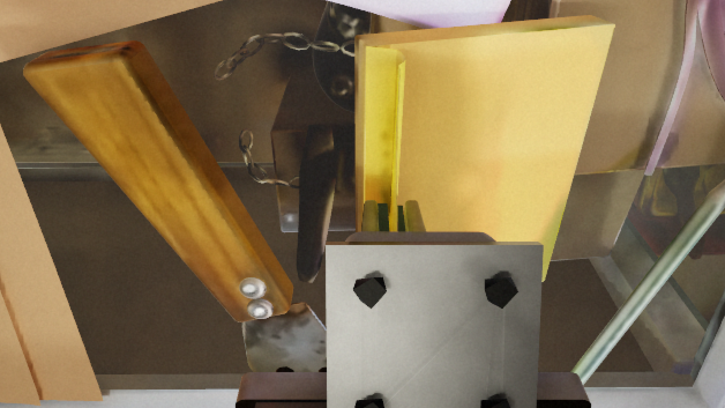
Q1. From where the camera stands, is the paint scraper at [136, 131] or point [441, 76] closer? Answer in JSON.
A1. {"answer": "point [441, 76]"}

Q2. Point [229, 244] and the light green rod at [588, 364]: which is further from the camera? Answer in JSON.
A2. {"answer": "light green rod at [588, 364]"}

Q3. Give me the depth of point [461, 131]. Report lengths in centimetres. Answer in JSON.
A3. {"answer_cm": 18.0}

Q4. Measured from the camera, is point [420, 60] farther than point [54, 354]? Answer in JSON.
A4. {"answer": false}

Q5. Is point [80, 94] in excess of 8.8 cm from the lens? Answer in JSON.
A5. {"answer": true}

